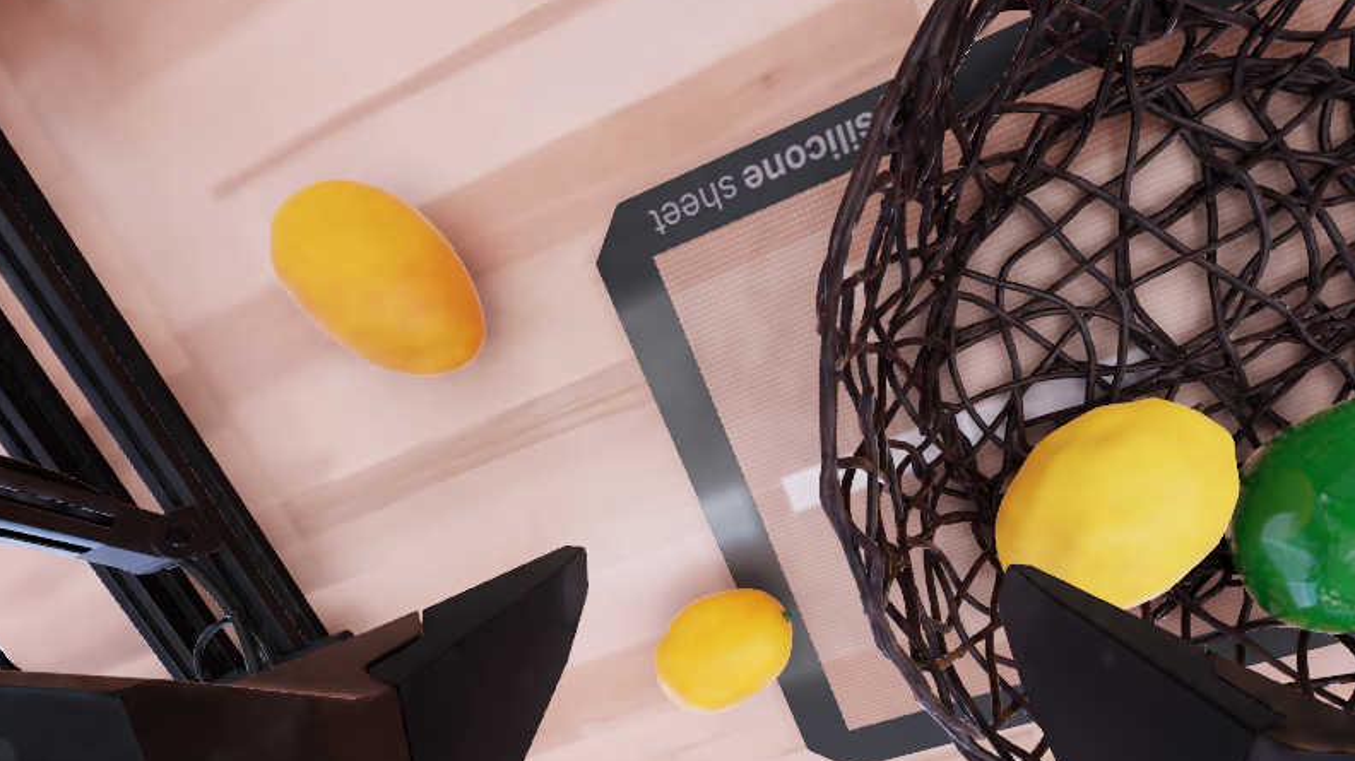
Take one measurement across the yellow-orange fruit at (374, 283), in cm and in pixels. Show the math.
True size ≈ 5.6 cm
Edges: (326, 333), (433, 225)
Apparent size = √((433 − 326)² + (333 − 225)²) = 152 px
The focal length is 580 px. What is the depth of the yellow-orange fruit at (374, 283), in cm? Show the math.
Depth = focal length × true size / apparent size = 580 × 5.6 / 152 = 21.4 cm
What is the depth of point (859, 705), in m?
0.296
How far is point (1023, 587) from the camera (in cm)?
9.9
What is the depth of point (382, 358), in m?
0.218
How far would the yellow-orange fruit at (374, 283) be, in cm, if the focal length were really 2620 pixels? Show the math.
Depth = focal length × true size / apparent size = 2620 × 5.6 / 152 = 96.5 cm
